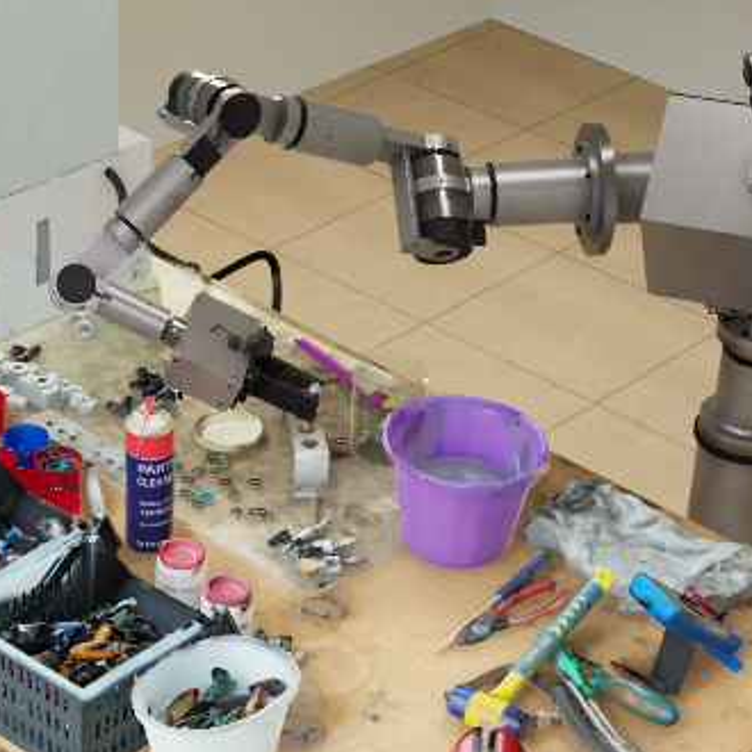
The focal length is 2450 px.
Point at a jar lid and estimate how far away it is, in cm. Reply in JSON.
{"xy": [217, 422], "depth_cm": 292.3}
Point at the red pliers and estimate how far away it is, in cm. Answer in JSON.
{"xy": [477, 634], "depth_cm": 257.1}
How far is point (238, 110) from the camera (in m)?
2.836
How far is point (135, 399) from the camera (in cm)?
297.1
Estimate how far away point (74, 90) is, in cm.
298.9
